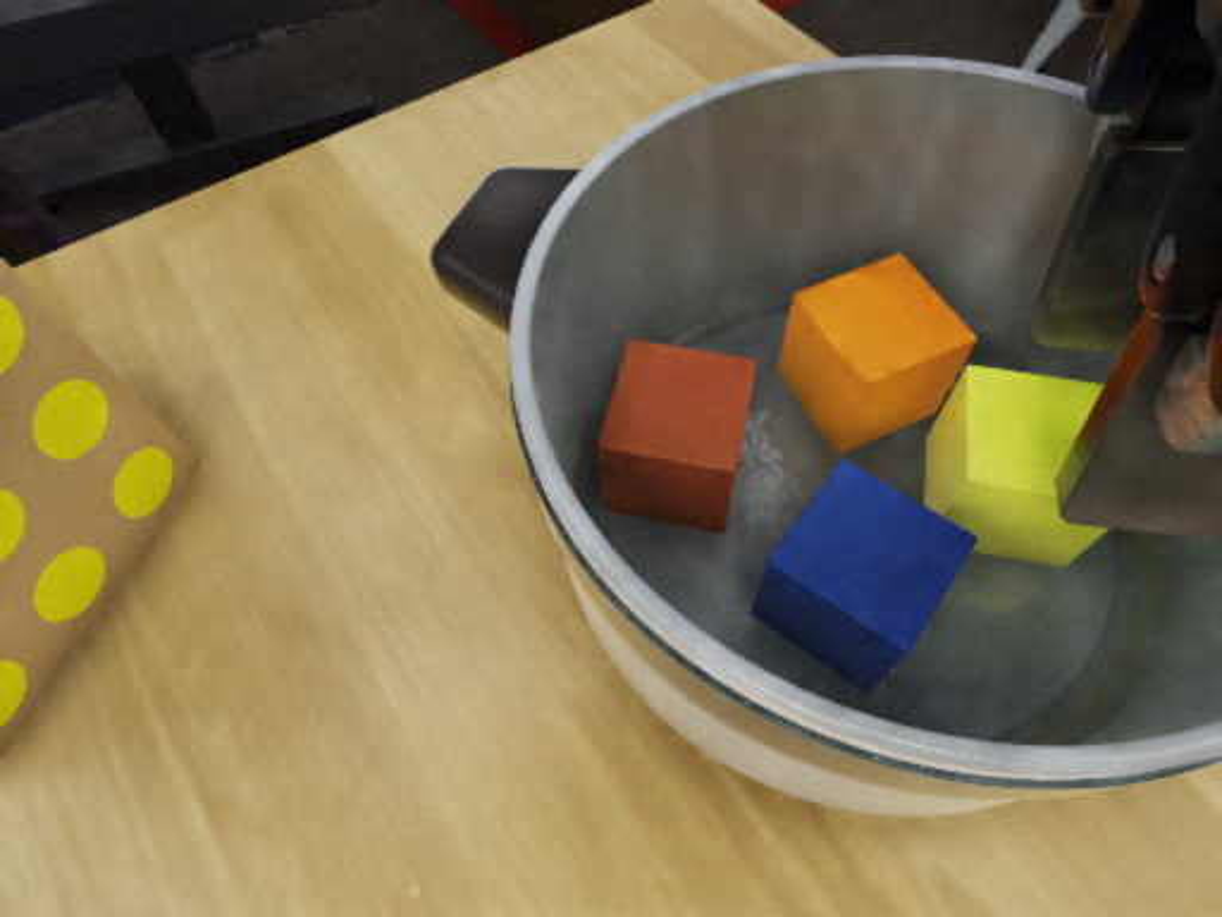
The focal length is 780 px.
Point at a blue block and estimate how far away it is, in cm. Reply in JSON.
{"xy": [879, 555], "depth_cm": 12.6}
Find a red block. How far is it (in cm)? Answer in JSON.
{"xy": [650, 462], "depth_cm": 13.8}
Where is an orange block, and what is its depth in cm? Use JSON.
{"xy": [905, 359], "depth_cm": 14.5}
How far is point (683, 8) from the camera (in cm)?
26.0
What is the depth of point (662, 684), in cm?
11.3
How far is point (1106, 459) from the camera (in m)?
0.10
